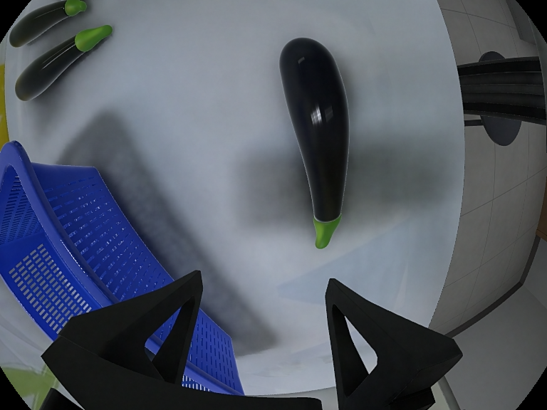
Estimate how far from the lens the eggplant near x=95, y=33 is. Measure in meters. 0.113
distance from camera to the blue plastic basket near x=38, y=197? Measure in meters. 0.078
What's the camera's distance to the surface at x=258, y=44? Measure in meters. 0.146
If I'm looking through this camera, how far away is the surface at x=204, y=344? Measure in meters. 0.192
In this picture, how far from the camera is the surface at x=320, y=109? Measure in meters. 0.128
In this image, which is closer: the surface at x=192, y=152 or the surface at x=282, y=255? surface at x=192, y=152
I want to know how far the surface at x=179, y=10 is from the camera. Measure in meters. 0.128
